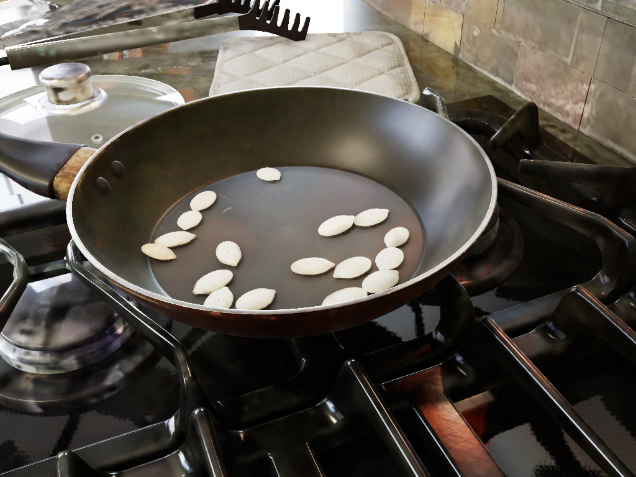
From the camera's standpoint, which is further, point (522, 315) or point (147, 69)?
point (147, 69)

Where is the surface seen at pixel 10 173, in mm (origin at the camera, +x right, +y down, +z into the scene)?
(-154, -33, 321)

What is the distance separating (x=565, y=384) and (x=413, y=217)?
0.11 metres

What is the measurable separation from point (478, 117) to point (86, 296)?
32.4 centimetres

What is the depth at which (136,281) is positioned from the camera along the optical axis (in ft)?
0.95

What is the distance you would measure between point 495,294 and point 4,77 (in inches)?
22.25

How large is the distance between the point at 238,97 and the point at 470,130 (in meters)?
0.21

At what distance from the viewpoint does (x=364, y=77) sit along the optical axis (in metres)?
0.63

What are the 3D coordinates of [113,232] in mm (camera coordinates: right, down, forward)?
(-100, -3, 313)

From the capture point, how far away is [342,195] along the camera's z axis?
35.9 cm

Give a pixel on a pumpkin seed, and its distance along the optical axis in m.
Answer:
(308, 267), 0.304 m

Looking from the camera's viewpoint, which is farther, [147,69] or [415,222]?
[147,69]

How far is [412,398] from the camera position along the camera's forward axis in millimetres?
284

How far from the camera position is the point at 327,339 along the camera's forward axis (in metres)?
0.31

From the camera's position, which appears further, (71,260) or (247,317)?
(71,260)

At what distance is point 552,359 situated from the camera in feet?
1.01

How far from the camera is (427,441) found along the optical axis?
0.897 ft

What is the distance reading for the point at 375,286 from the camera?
0.955 ft

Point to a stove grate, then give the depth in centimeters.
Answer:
[567,341], 30.4 centimeters
